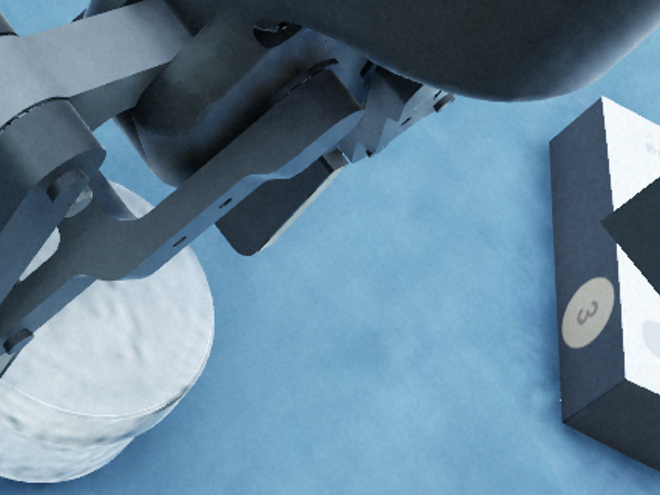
The distance from the camera to point (104,82) is 14.7 cm.
From the lens, point (321,94) is about 17.6 cm away.
In this image, the depth of point (102,286) is roughly 26.0 cm.
The real-world distance between point (336,133) and point (639,142) is approximately 24.9 cm.
Along the camera's viewing axis, point (53,366) is 24.4 cm out.
Checking point (639,142) against point (336,133), the one with less depth is point (336,133).
The distance separating point (629,381) and point (321,94) is roughly 19.7 cm.
Measured point to point, point (104,82) and point (53,366) are 10.9 cm apart.
